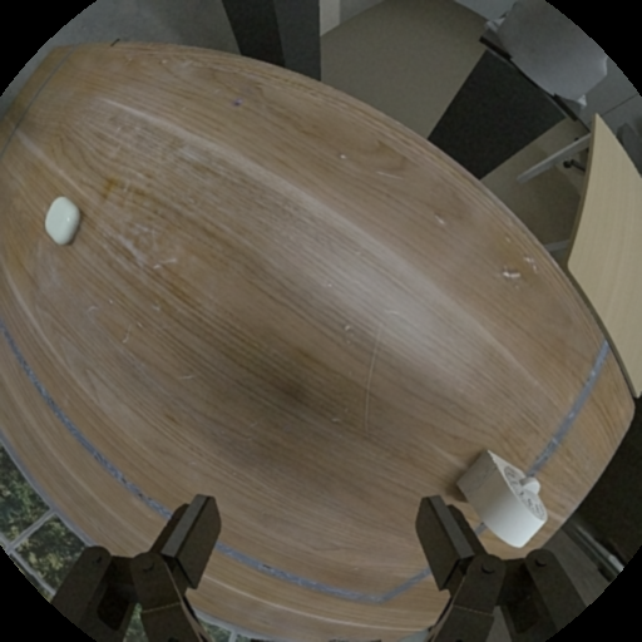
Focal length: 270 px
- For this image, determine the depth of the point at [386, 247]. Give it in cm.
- approximately 19.4cm
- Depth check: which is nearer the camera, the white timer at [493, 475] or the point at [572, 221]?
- the white timer at [493, 475]
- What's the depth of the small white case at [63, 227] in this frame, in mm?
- approximately 173mm
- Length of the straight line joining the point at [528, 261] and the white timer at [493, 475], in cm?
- approximately 19.5cm
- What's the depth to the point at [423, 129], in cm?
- approximately 99.2cm
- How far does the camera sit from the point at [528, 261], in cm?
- approximately 19.2cm
